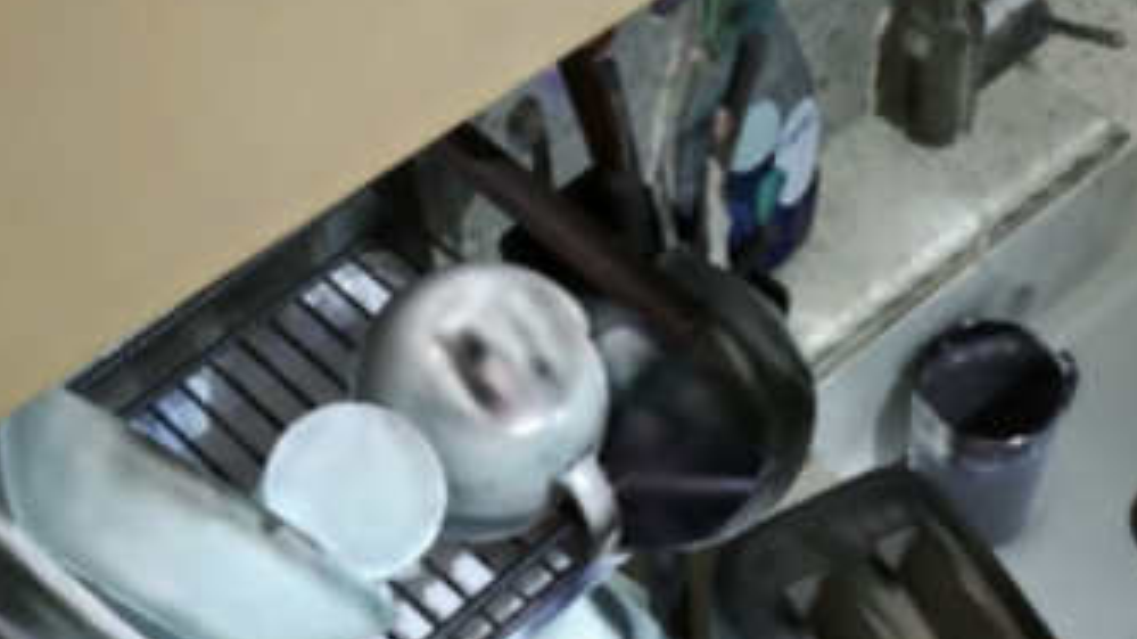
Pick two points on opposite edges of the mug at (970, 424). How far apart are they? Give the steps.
True size ~ 10.4 cm
Opposite edges: (911, 404), (1051, 452)
Apparent size = sqrt((1051 - 911)**2 + (452 - 404)**2) = 148 px
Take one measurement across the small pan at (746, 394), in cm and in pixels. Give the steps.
True size ~ 9.3 cm
Opposite edges: (608, 416), (811, 374)
Apparent size = sqrt((811 - 608)**2 + (416 - 374)**2) = 207 px
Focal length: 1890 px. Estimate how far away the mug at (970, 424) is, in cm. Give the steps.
Depth = focal length * true size / apparent size = 1890 * 10.4 / 148 = 132.8 cm
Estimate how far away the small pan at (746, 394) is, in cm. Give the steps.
Depth = focal length * true size / apparent size = 1890 * 9.3 / 207 = 84.9 cm
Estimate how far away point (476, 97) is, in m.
0.584
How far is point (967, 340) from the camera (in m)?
1.370
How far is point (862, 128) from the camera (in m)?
1.373
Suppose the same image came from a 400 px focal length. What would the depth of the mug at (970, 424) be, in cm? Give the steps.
Depth = focal length * true size / apparent size = 400 * 10.4 / 148 = 28.1 cm
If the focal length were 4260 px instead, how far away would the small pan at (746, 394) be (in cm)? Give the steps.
Depth = focal length * true size / apparent size = 4260 * 9.3 / 207 = 191.4 cm
